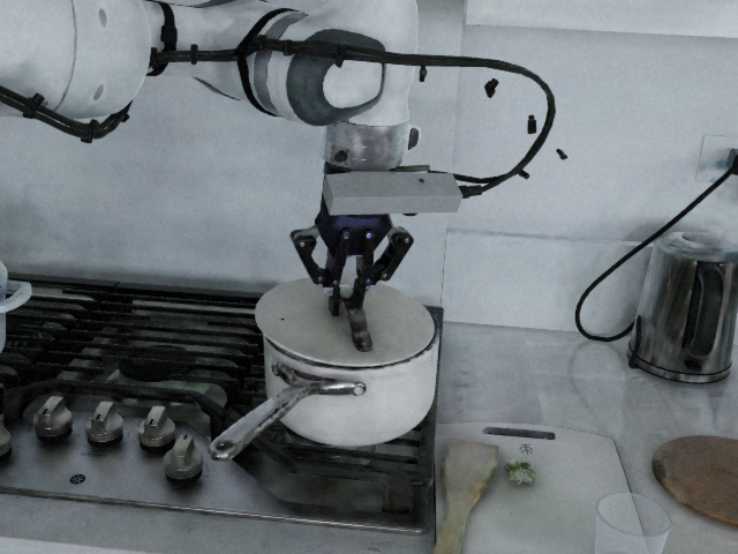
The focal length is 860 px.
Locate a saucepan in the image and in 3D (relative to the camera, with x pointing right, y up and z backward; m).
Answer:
(369, 413), at (0.001, -0.144, -0.904)

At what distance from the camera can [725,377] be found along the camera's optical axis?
1256mm

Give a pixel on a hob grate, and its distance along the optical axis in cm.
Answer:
[46,382], 105.4 cm

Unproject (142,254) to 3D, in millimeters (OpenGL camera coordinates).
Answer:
(-374, 37, -1418)

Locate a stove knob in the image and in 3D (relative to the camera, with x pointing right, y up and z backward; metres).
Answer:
(104, 418), at (-0.299, -0.160, -0.969)

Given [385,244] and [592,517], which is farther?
[385,244]

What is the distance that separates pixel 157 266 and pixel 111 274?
3.26 inches

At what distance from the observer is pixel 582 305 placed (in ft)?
4.50

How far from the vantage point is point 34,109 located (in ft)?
1.80

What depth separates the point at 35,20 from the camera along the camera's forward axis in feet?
1.78

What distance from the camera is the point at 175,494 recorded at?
915 mm

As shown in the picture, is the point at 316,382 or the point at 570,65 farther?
the point at 570,65

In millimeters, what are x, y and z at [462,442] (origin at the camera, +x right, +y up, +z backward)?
(112, -196, -1018)

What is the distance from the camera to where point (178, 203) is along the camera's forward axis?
1381 millimetres

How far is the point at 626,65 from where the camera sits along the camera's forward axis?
4.132 feet

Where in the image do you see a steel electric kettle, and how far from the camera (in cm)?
[707,301], 113.6 cm

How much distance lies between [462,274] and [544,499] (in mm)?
504

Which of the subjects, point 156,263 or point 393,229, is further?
point 156,263

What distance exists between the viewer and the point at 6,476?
93.2cm

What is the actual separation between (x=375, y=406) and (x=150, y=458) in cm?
27.0

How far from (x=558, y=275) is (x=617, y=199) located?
0.15 m
